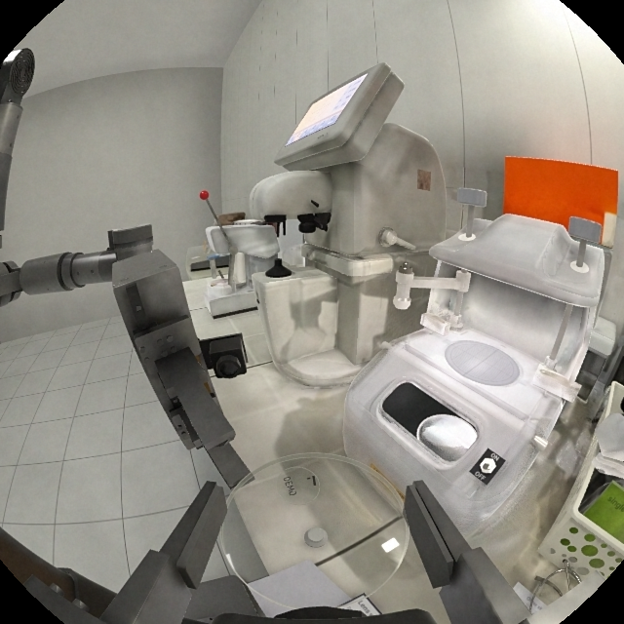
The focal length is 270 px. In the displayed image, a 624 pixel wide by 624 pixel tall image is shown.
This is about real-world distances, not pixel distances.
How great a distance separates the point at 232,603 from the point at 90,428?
1325mm

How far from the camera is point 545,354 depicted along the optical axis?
187 mm

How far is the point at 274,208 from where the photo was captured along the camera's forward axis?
12.09 inches

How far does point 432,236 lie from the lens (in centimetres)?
36.7

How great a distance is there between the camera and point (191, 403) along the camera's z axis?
12.0 cm

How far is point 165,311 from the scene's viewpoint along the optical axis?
15.5cm

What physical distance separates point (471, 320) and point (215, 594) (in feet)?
3.607

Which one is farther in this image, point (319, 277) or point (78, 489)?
point (78, 489)

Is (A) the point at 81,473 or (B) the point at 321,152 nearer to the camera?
(B) the point at 321,152

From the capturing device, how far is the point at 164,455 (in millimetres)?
1140

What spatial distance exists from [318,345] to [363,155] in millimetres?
267

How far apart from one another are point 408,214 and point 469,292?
14.0 cm

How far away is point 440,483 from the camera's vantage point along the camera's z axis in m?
0.143

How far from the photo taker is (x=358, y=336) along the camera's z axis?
0.366m

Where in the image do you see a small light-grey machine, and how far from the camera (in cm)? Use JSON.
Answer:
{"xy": [233, 301], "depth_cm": 60.5}

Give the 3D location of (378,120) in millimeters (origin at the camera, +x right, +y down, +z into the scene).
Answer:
(74, -212, 246)

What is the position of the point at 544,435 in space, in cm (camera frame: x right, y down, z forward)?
(15.5, 8.2, 12.3)

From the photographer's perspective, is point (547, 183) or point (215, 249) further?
point (215, 249)
